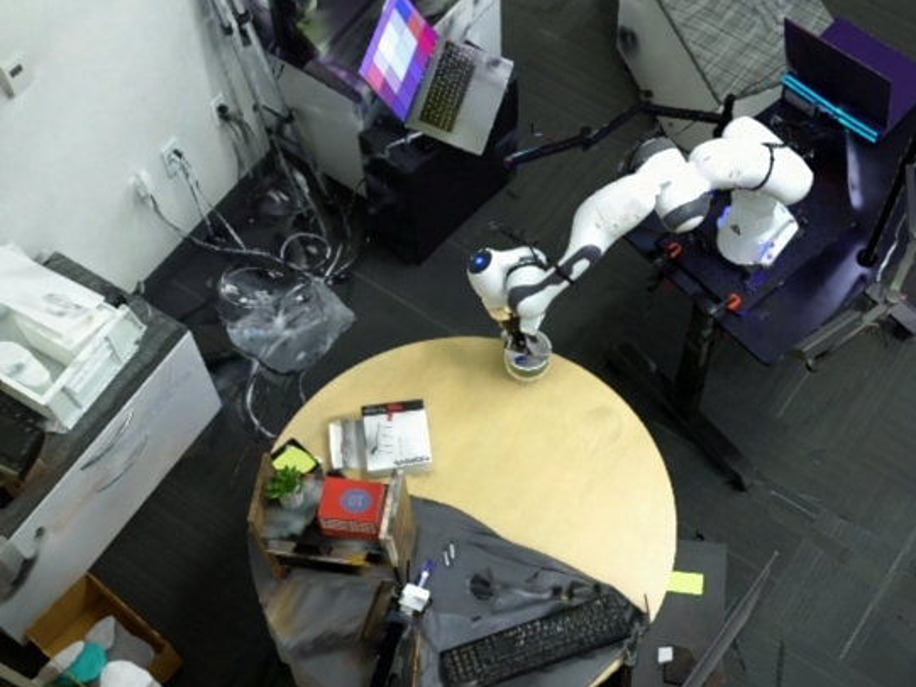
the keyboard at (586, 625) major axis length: 0.4 m
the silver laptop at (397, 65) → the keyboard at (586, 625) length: 1.9 m
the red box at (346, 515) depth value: 2.8 m
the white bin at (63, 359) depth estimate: 3.5 m
